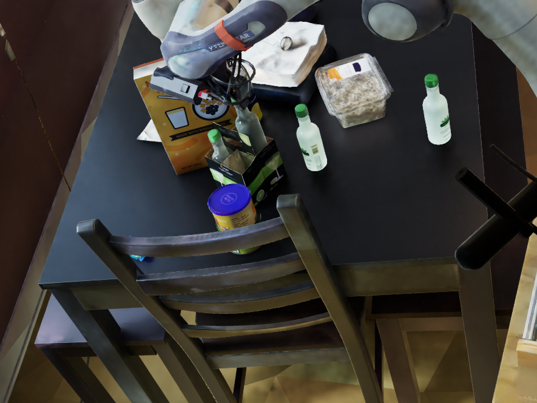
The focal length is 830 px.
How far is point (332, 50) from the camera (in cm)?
204.3
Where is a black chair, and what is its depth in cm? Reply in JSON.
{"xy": [221, 342], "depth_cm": 193.7}
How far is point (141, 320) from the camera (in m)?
2.063
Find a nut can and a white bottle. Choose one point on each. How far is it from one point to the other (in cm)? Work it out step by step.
Nut can: at (241, 210), depth: about 162.8 cm
White bottle: at (435, 105), depth: about 167.6 cm
Difference across the image: about 44.8 cm
Depth difference = 167.6 - 162.8 = 4.8 cm
Straight-line distance = sqrt(difference across the image^2 + depth difference^2) = sqrt(44.8^2 + 4.8^2) = 45.1 cm
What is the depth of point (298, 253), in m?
1.533
